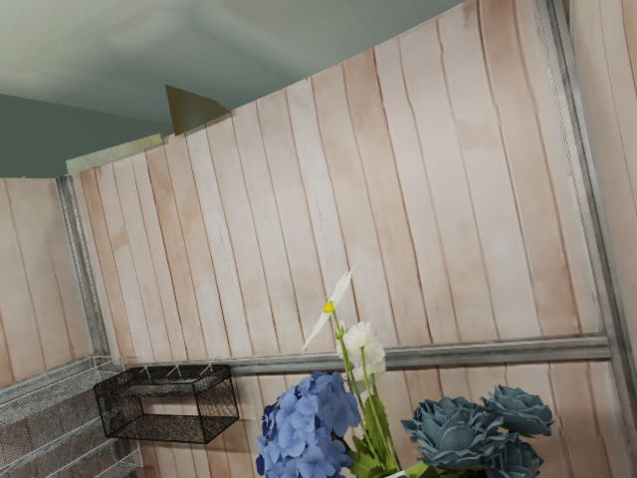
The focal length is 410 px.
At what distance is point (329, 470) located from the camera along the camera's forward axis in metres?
0.42

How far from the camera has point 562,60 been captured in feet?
1.98

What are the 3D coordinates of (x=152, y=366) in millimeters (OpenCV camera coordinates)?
(-421, 325, 1051)

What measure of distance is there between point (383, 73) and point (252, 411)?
0.80 metres

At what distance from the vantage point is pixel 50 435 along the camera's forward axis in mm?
1029

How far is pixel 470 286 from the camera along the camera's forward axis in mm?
732

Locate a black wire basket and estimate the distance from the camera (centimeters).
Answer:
[109, 393], 99.8 centimeters

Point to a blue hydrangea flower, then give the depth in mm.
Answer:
(300, 413), 444 mm

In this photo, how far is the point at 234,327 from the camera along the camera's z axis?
0.99 meters

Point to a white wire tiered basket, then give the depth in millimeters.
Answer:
[23,461], 901 millimeters

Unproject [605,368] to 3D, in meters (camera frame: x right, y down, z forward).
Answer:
(0.448, 0.203, 0.645)

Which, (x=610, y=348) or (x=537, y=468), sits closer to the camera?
(x=537, y=468)

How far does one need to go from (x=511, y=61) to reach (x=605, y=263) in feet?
1.12

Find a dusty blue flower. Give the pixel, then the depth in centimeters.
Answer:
(449, 436), 41.6 centimeters

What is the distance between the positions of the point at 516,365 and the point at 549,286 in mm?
151

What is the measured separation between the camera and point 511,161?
2.222 ft

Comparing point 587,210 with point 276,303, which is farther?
point 276,303

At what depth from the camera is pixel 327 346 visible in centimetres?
88.0

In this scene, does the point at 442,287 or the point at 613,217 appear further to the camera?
the point at 442,287

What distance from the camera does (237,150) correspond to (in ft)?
3.09

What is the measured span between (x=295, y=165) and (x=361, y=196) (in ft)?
0.55
